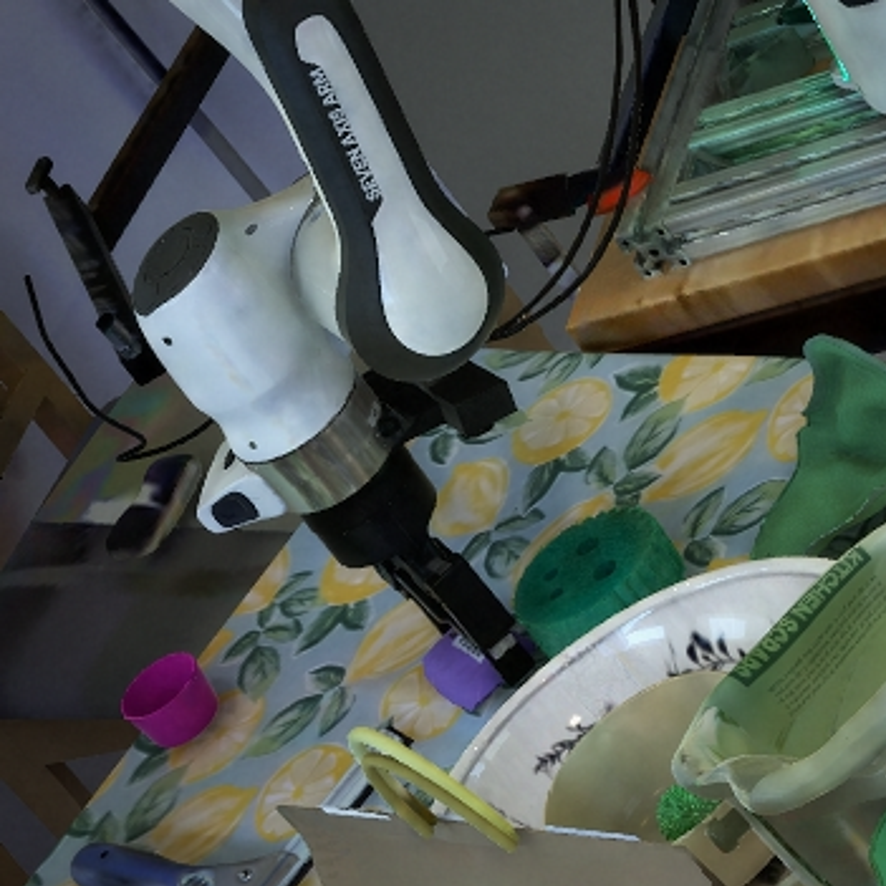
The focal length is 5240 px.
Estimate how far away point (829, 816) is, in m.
2.592
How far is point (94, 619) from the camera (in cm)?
413.7
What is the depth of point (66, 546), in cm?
424.4
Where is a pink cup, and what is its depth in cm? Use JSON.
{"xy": [167, 697], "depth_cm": 336.7}
